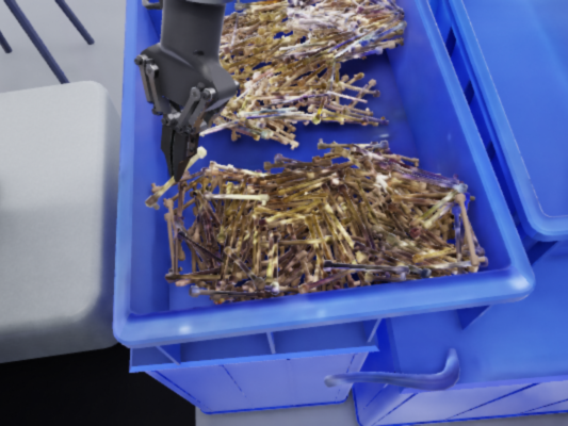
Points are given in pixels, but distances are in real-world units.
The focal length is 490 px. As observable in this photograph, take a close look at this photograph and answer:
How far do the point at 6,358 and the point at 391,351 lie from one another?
0.814 meters

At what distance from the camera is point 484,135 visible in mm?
646

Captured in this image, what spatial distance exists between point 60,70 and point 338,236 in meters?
1.088

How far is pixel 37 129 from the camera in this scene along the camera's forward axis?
1.066 m

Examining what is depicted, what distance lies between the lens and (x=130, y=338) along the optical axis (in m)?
0.466

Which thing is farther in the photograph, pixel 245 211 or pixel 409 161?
pixel 409 161

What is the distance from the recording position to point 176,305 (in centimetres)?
62.1

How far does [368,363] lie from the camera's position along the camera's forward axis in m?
0.814

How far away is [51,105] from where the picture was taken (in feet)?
3.596

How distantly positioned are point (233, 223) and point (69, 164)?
61.2 centimetres

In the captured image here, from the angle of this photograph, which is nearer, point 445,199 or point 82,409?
point 445,199

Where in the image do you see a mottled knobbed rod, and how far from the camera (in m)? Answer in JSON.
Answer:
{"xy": [275, 240], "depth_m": 0.515}

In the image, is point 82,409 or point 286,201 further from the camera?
point 82,409

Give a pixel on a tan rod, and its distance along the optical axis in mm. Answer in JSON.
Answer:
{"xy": [458, 199], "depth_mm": 544}

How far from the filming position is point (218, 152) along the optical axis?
729mm

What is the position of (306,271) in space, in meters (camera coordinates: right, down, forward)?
(0.024, 0.064, 0.542)

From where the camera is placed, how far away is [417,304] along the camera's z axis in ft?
1.553

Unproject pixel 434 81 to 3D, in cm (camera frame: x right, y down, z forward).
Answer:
(19.0, -16.7, 63.4)

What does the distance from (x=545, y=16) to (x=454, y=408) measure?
660mm
